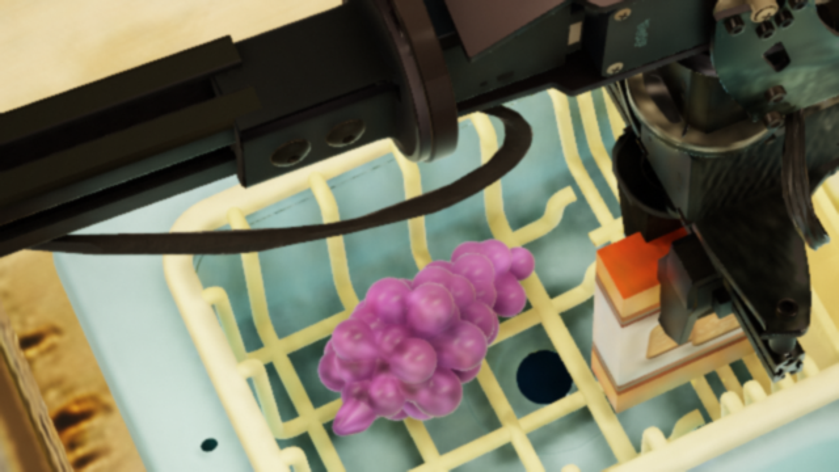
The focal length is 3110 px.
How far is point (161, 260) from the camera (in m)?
0.86
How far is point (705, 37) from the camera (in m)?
0.68
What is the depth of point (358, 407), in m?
0.86
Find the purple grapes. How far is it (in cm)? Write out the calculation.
Position in the image: (410, 359)
Edge pixels: (351, 435), (479, 242)
Apparent span = √((479 - 351)² + (435 - 242)²) = 232 px
Physical span ≈ 6.8 cm
Distance = focal length × physical span / apparent span = 3110 × 6.8 / 232 = 91.2 cm
